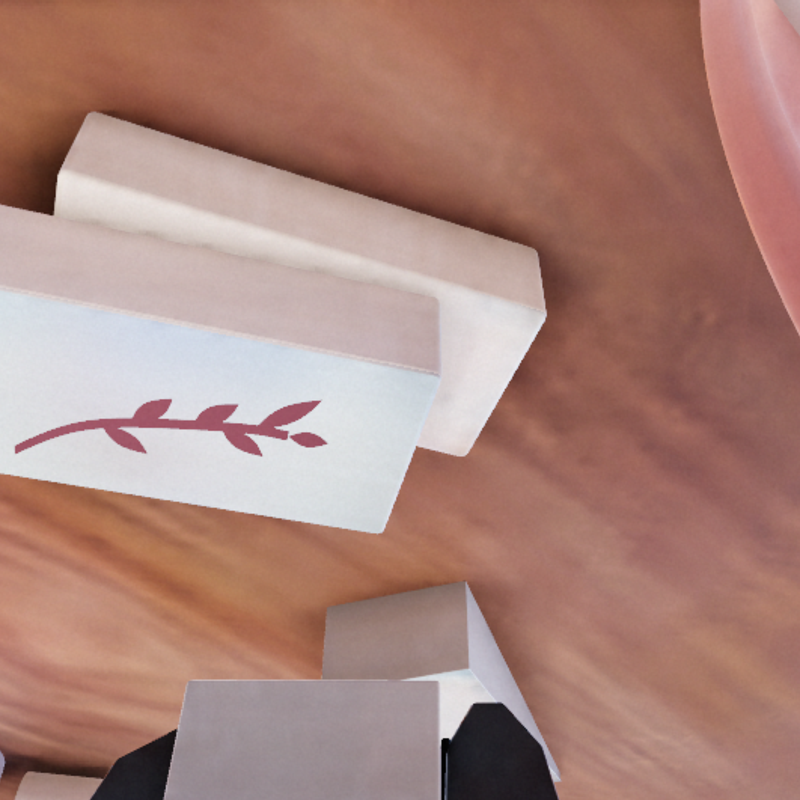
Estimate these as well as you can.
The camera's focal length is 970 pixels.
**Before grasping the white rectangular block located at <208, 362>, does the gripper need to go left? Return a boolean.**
True

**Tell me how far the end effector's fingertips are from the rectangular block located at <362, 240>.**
Approx. 6.4 cm

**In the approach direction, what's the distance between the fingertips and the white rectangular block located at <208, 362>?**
Approx. 2.1 cm

